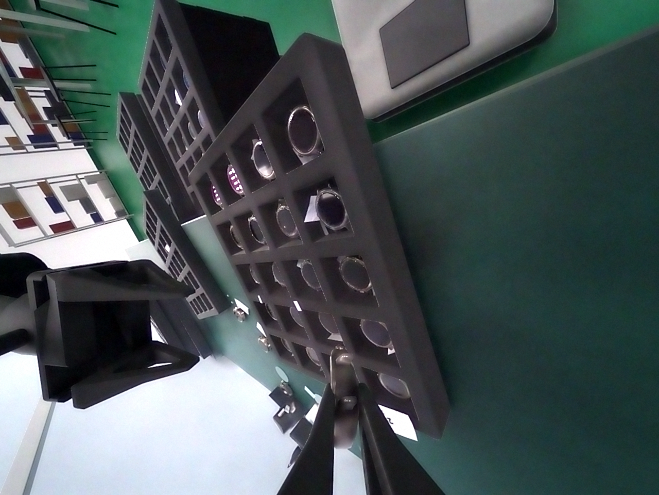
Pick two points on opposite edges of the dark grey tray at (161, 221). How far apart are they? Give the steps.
True size ≈ 37.2 cm
Edges: (142, 196), (216, 314)
Apparent size = √((216 - 142)² + (314 - 196)²) = 139 px
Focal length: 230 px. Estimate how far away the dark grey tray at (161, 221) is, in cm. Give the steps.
Distance from the camera = focal length × true size / apparent size = 230 × 37.2 / 139 = 61.6 cm
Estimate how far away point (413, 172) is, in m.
0.174
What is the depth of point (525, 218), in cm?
14.3
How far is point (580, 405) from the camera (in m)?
0.166
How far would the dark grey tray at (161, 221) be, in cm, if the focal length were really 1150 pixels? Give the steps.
Distance from the camera = focal length × true size / apparent size = 1150 × 37.2 / 139 = 307.8 cm
